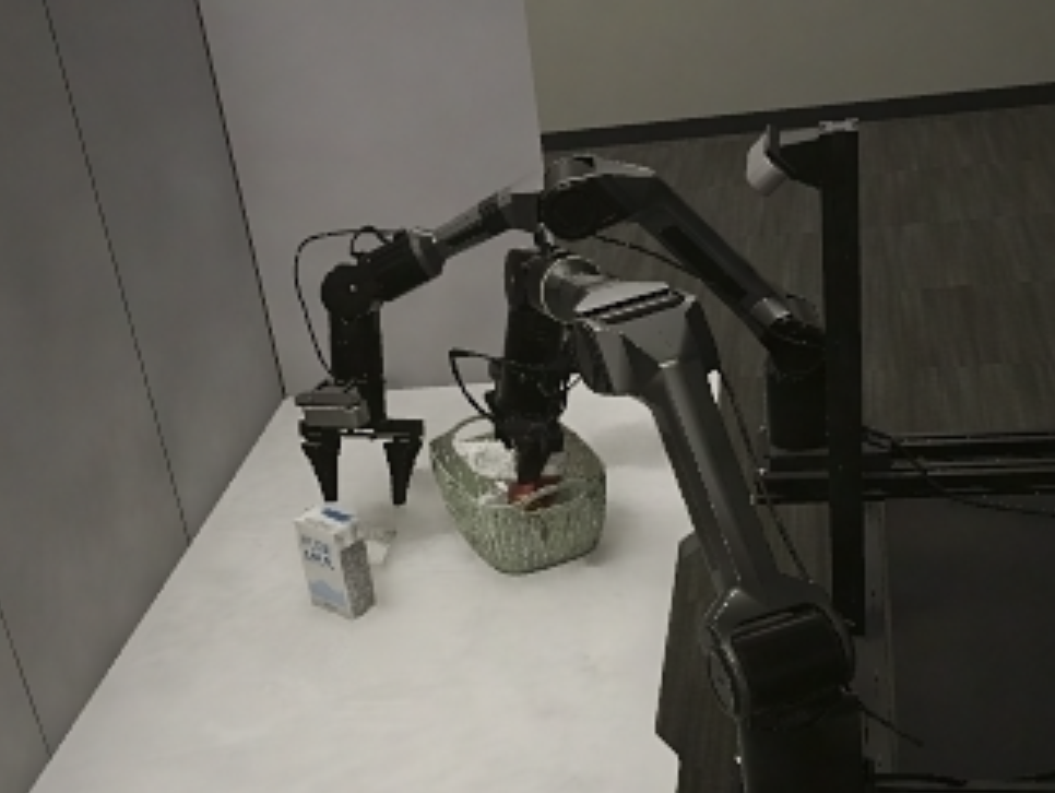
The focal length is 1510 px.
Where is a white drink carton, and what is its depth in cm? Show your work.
Position in the image: (339, 548)
Edges: (325, 508), (347, 618)
Apparent size = √((347 - 325)² + (618 - 508)²) = 112 px
Real size ≈ 11.8 cm
Distance from the camera = focal length × real size / apparent size = 1510 × 11.8 / 112 = 159.1 cm
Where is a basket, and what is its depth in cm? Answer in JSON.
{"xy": [568, 532], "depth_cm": 158.4}
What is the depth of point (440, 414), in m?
1.989
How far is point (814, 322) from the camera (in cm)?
157.9
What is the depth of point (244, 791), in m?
1.364
